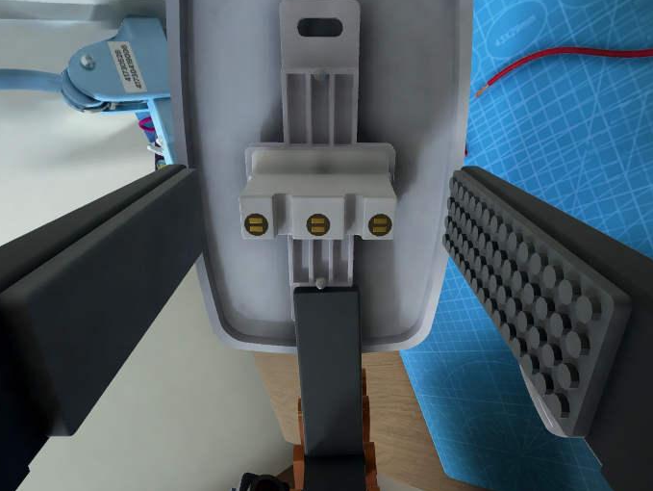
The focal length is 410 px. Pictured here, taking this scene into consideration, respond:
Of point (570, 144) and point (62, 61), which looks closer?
point (570, 144)

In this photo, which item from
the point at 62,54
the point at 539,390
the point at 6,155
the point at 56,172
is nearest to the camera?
the point at 539,390

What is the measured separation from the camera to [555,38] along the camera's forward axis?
0.855 ft

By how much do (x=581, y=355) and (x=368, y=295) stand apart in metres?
0.101

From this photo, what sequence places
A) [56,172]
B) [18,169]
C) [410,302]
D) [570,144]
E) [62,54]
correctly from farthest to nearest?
1. [56,172]
2. [18,169]
3. [62,54]
4. [570,144]
5. [410,302]

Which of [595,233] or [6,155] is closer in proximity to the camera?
[595,233]

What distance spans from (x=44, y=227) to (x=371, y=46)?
0.307ft

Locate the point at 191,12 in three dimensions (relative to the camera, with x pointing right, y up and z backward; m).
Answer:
(-0.036, 0.062, -0.112)

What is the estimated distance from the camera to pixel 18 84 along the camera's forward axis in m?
0.370

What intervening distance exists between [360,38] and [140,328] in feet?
0.308

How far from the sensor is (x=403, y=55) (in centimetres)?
11.7

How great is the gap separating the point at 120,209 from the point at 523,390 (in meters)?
0.368

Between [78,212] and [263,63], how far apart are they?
0.239ft

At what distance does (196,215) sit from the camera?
0.328 feet

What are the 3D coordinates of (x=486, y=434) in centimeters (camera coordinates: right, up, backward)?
(15.5, -18.4, -39.5)

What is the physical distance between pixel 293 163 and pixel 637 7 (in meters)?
0.233

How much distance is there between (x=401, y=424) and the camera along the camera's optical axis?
501 millimetres

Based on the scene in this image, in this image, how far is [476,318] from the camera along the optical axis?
366 millimetres

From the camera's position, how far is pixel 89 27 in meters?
0.427

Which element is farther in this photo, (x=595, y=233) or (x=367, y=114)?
(x=367, y=114)

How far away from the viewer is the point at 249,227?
99mm

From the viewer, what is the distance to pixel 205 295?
0.465 feet

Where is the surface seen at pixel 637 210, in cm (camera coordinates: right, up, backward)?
(18.9, 2.1, -25.0)
